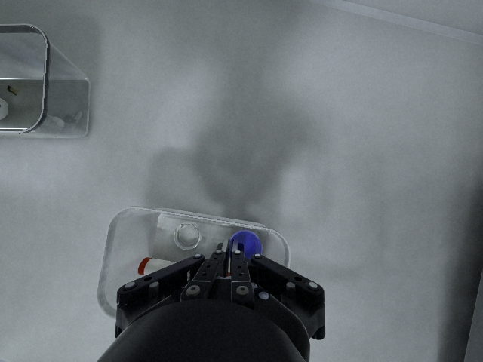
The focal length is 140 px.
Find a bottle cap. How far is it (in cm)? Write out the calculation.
Position in the image: (189, 237)
Edges: (177, 245), (198, 225)
Apparent span = √((198 − 177)² + (245 − 225)²) = 29 px
Real span ≈ 3.5 cm
Distance from the camera = focal length × real span / apparent span = 140 × 3.5 / 29 = 16.9 cm
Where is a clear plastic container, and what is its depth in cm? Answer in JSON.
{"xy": [43, 95], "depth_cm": 13.8}
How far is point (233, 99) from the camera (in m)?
0.190
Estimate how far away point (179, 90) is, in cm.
19.2
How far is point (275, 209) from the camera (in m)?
0.184
